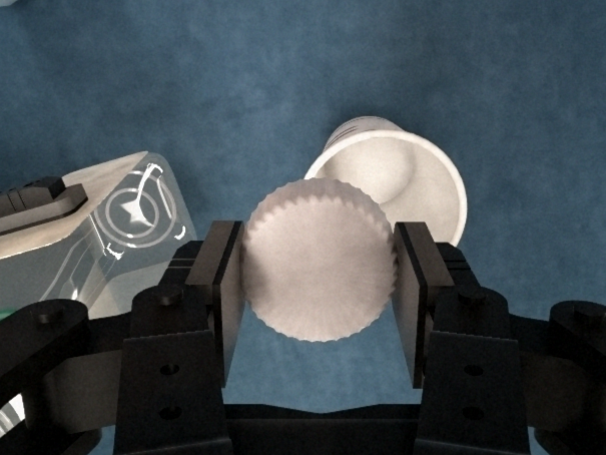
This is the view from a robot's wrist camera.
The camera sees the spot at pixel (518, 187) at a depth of 38 centimetres.
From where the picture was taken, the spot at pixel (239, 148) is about 37 centimetres away.
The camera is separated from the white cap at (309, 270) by 15 centimetres.
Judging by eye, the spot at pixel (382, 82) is 36 centimetres from the camera.
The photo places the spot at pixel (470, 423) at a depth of 7 centimetres.
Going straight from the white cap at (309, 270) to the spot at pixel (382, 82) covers 23 centimetres.
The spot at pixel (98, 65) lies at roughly 36 centimetres from the camera.
